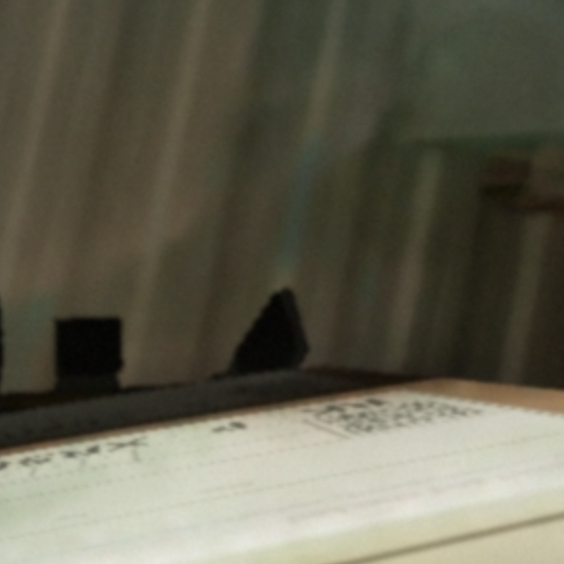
Using depth, how far is point <558, 65> from point <242, 379>?
[a] 10.3 cm [b] 6.3 cm [c] 16.7 cm [d] 27.1 cm
-> [a] 10.3 cm
Is point <398, 198> less than 38 cm away from where the picture was taken?
[a] No [b] Yes
-> [b] Yes
What's the range from the camera to point <558, 65>?
[a] 8.4 cm [b] 17.7 cm [c] 37.3 cm
-> [b] 17.7 cm
At what distance from the camera does point <456, 148> appear?
[a] 16.9 cm [b] 11.5 cm [c] 36.4 cm [d] 24.8 cm
-> [a] 16.9 cm
How far does point <248, 188> lie from the point of view of this shot?
[a] 15.7 cm [b] 3.7 cm [c] 1.8 cm [d] 7.6 cm
-> [a] 15.7 cm
